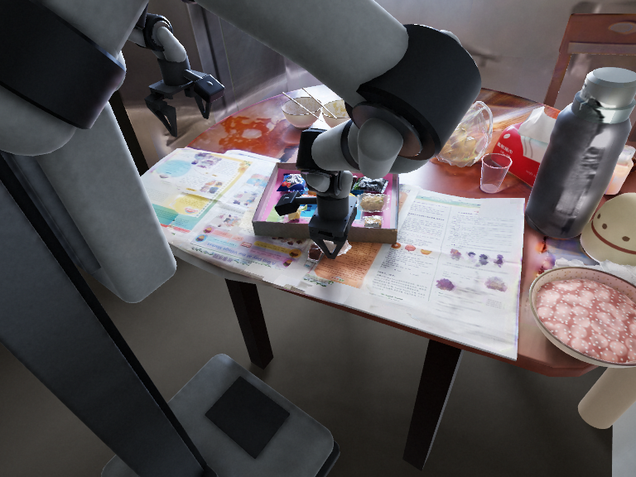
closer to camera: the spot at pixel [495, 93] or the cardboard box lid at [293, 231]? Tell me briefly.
The cardboard box lid at [293, 231].
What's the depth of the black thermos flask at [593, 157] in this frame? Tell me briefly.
Somewhere near 71.4 cm.
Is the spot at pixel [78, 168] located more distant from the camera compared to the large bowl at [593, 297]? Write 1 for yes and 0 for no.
0
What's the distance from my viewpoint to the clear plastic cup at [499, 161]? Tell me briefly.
94.4 cm from the camera.
